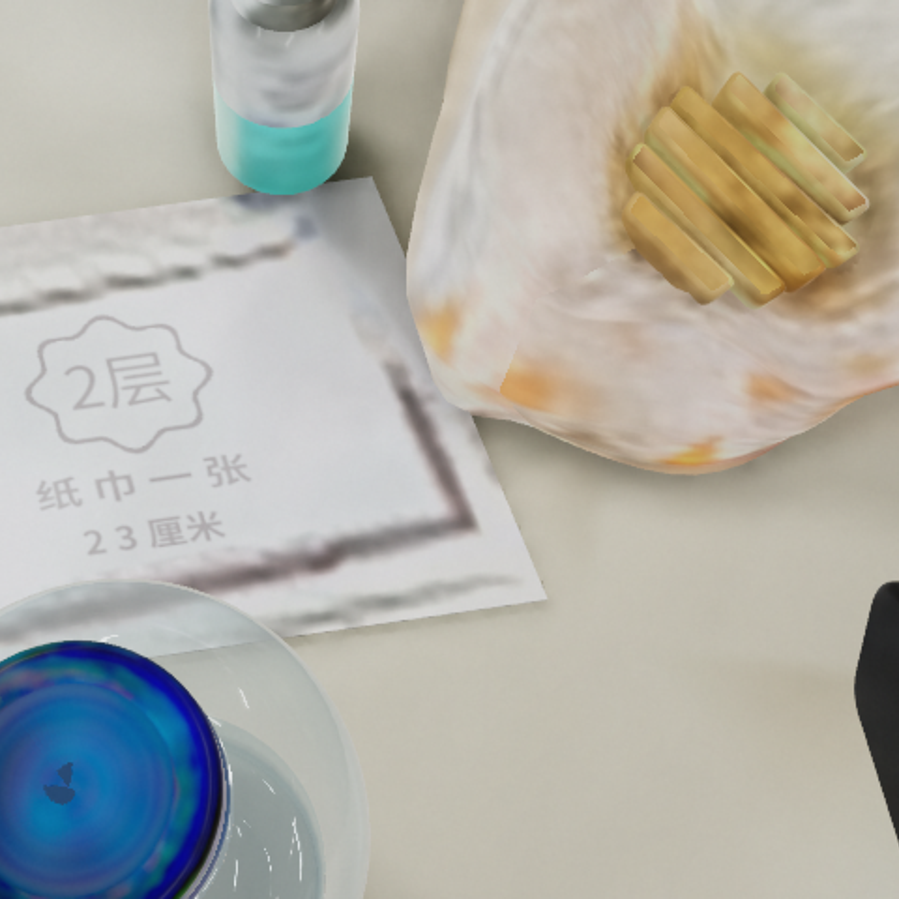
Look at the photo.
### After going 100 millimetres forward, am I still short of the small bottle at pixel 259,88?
yes

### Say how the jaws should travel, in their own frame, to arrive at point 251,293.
The hand-frame displacement from the fingertips to point 251,293 is 7 millimetres left, 81 millimetres down and 276 millimetres forward.

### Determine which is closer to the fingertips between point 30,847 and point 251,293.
Looks like point 30,847.

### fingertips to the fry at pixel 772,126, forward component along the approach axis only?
Something like 272 millimetres.

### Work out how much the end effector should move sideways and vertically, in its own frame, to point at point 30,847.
To line the gripper up with point 30,847 in its own frame, it should move 24 millimetres left and 43 millimetres down.

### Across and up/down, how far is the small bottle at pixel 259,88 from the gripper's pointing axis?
Move the gripper 4 millimetres left and 23 millimetres down.

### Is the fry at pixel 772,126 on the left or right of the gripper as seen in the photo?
Confirmed: right.

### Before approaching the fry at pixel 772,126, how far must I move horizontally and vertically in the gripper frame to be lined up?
The sideways and vertical offset from the gripper's axis to the fry at pixel 772,126 is 125 millimetres right and 35 millimetres down.

